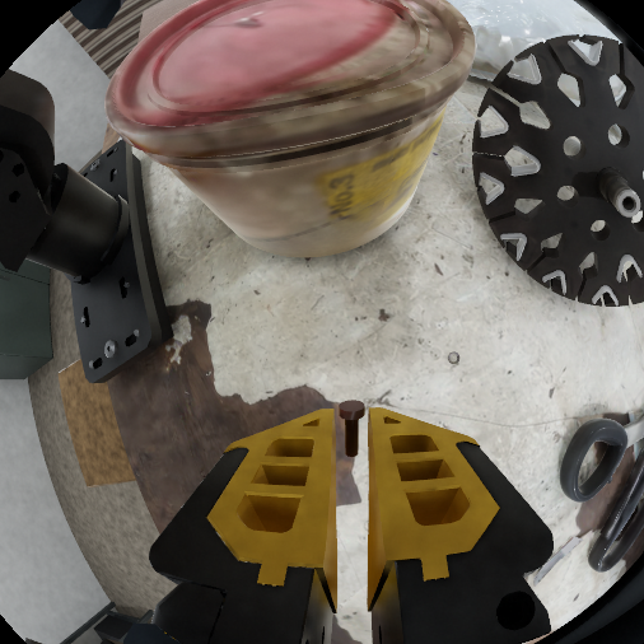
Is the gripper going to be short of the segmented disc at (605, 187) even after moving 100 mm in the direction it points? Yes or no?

no

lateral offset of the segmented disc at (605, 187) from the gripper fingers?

Taken left-right from the claw, the segmented disc at (605, 187) is located 120 mm to the right.

